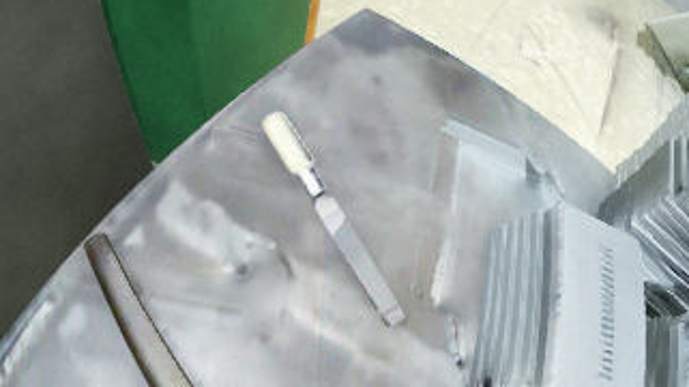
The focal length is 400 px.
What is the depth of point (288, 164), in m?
0.375
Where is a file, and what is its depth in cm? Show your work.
Location: (286, 134)
Endpoints: (269, 114), (399, 321)
Apparent size = √((399 − 269)² + (321 − 114)²) = 244 px
True size ≈ 23.6 cm
Depth = focal length × true size ÷ apparent size = 400 × 23.6 ÷ 244 = 38.7 cm
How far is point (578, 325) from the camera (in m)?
0.260
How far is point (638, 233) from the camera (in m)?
0.340
